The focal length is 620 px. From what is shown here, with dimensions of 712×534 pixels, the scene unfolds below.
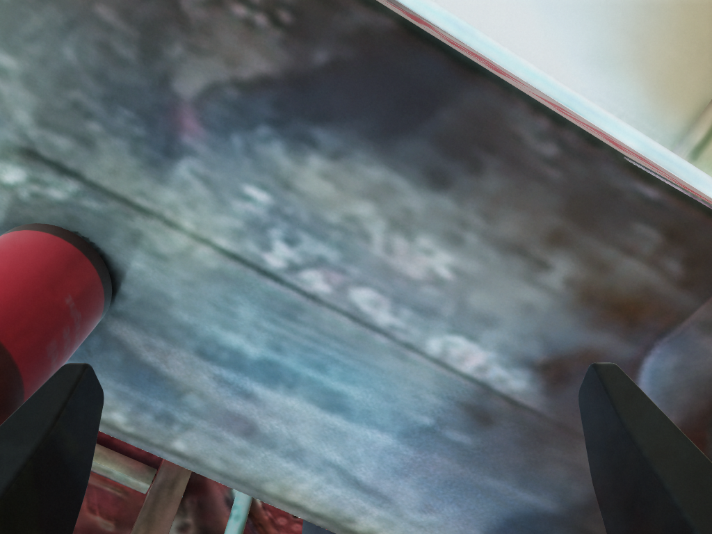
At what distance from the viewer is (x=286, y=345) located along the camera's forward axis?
0.30 meters

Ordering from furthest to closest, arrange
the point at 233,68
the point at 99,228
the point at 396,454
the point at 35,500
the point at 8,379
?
the point at 396,454 → the point at 99,228 → the point at 233,68 → the point at 8,379 → the point at 35,500

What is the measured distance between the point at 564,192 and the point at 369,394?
13.3 cm

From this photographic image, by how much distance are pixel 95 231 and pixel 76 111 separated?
52 millimetres

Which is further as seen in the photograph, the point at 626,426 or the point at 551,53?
the point at 551,53

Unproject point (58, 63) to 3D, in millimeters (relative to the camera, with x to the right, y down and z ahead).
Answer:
(-119, -82, 247)

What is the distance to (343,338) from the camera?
0.966ft

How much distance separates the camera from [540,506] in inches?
13.16

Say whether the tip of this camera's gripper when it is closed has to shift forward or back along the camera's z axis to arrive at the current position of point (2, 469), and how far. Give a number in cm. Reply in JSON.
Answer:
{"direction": "back", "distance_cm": 2.4}

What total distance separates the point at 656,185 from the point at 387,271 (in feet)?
0.40

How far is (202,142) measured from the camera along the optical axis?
0.26m

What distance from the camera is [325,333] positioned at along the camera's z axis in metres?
0.29

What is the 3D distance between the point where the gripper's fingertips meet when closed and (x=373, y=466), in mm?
231

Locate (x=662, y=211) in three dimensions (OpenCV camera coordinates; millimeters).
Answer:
(135, -24, 271)

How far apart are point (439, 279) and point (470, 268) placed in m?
0.01

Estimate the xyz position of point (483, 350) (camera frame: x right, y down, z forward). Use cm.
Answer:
(6.2, 4.0, 29.7)

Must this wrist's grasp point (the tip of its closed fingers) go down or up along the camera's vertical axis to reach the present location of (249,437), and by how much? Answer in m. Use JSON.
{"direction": "down", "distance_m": 0.068}

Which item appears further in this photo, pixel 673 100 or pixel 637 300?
pixel 637 300

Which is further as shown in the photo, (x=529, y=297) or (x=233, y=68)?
(x=529, y=297)

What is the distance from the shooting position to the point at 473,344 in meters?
0.30

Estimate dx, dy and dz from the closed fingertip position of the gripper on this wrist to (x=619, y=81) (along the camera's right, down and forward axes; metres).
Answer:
(0.096, -0.086, 0.109)

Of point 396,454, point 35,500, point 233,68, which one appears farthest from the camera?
point 396,454

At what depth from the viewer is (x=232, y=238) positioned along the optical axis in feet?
0.90

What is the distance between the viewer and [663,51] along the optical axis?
0.21 metres

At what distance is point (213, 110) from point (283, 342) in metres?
0.11

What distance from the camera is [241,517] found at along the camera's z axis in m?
1.28

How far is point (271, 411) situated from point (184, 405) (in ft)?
0.14
